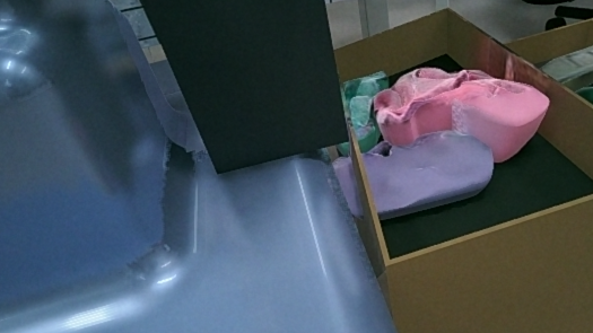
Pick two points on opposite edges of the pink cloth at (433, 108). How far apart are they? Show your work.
Real size ≈ 19.7 cm
Opposite edges: (375, 98), (538, 126)
Size in the image = sqrt((538 - 375)^2 + (126 - 98)^2) = 165 px
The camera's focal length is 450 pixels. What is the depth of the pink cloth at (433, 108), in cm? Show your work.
Distance from the camera = focal length * real size / size in the image = 450 * 19.7 / 165 = 53.7 cm
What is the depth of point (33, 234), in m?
0.31
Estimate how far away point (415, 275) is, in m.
0.38
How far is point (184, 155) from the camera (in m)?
0.48
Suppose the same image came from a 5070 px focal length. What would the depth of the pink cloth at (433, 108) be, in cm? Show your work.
Distance from the camera = focal length * real size / size in the image = 5070 * 19.7 / 165 = 605.3 cm
